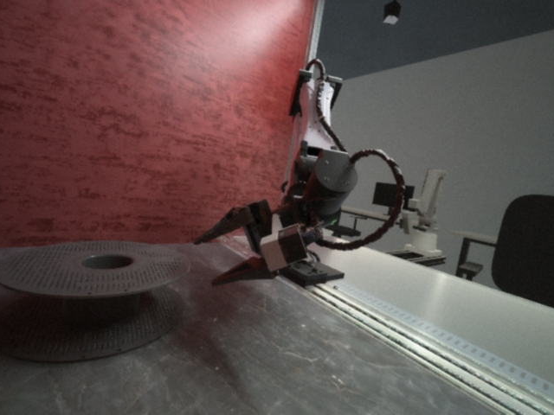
For this photo, is the grey round spool at <132, 300> or pixel <45, 228> closer to the camera?
1: pixel <45, 228>
2: the grey round spool at <132, 300>
Answer:
2
For this photo, is pixel <44, 288> or pixel <125, 131> closer to the camera?
1: pixel <44, 288>
2: pixel <125, 131>
Answer:
1
For this photo, is pixel <28, 41> or pixel <366, 333> closer to the camera?
1: pixel <28, 41>
2: pixel <366, 333>
Answer:
2
For this photo, is pixel <68, 230> or pixel <16, 320> closer to the camera?
1: pixel <16, 320>
2: pixel <68, 230>
Answer:
1
